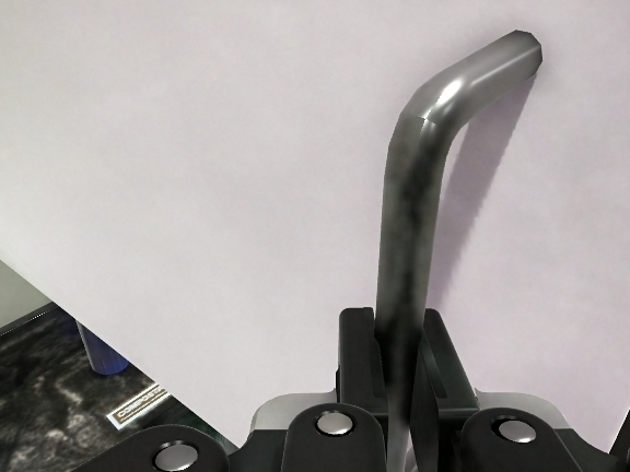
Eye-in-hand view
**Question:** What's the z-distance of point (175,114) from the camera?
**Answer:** It's roughly 167mm from the lens.

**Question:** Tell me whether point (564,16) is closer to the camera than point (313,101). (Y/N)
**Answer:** Y.

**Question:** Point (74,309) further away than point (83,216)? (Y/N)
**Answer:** Y.

